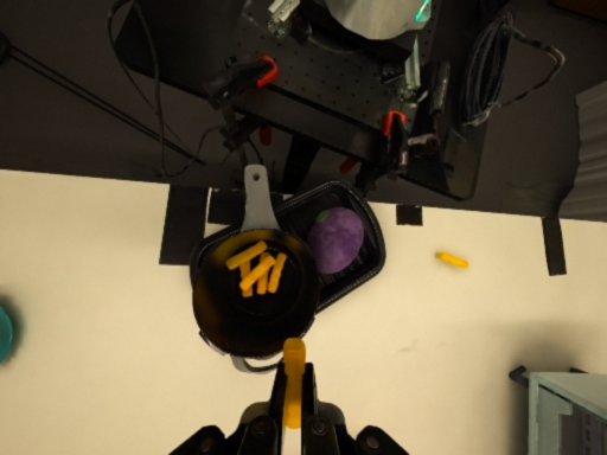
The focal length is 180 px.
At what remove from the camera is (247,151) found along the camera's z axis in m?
1.04

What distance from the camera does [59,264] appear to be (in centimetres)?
21.4

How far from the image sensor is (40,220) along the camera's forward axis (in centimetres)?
21.4

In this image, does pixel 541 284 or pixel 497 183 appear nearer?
pixel 541 284

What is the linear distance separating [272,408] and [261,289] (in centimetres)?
15.6

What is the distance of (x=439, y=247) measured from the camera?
1.014ft

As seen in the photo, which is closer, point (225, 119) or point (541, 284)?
point (225, 119)

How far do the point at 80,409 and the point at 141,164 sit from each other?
108.1 centimetres

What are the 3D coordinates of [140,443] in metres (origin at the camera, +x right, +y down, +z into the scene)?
(-0.193, 0.257, 0.214)

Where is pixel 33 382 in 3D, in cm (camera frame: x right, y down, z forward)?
(-30.1, 17.3, 20.1)

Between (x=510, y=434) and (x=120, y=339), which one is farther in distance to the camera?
(x=510, y=434)

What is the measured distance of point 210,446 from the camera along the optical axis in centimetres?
6.3

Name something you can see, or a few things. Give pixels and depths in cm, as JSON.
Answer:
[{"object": "purple vegetable", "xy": [338, 251], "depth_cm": 20.6}, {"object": "yellow fry", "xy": [247, 282], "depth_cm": 22.0}, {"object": "black saucepan", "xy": [243, 328], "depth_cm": 20.1}]

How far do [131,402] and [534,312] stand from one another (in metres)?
0.65

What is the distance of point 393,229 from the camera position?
29.6cm

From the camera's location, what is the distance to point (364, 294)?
27.9 cm

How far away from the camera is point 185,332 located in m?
0.23

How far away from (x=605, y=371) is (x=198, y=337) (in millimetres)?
753
